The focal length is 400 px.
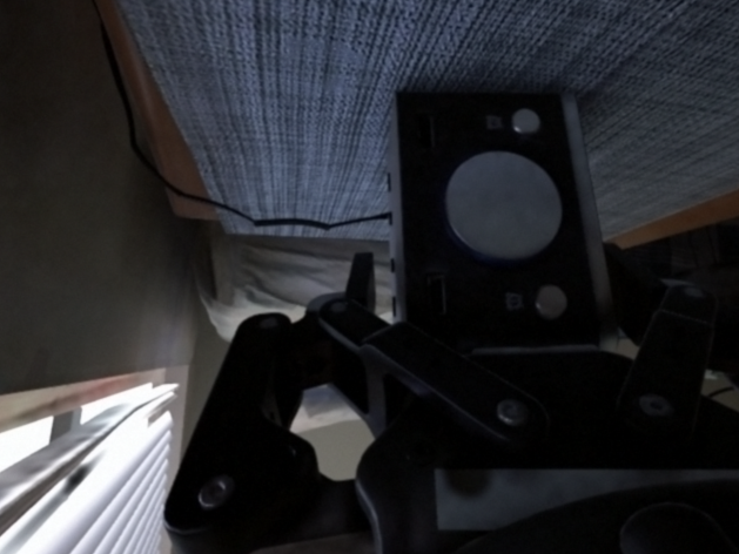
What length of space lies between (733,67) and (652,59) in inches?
1.35

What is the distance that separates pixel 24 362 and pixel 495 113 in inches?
12.76

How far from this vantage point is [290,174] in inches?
8.59

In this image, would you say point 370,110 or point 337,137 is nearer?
point 370,110

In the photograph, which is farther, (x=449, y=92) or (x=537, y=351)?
(x=449, y=92)

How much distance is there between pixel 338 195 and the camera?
24.8cm

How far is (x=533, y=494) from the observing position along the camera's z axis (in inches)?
2.48

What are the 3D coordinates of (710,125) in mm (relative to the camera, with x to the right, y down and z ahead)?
(161, -72, 170)

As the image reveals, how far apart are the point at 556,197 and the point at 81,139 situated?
1.219 feet

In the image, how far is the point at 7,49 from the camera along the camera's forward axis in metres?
0.225

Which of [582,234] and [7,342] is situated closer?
[582,234]

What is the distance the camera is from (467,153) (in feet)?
0.445

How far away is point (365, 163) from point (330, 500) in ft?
0.543

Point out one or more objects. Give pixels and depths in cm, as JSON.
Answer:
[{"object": "black power cable", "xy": [145, 160], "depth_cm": 18.1}]

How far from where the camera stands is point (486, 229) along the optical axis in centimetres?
12.7

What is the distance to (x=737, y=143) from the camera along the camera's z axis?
18.7 cm

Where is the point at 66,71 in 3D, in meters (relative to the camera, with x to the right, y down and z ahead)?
(-0.215, -0.151, 0.298)

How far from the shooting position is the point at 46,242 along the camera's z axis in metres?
0.298
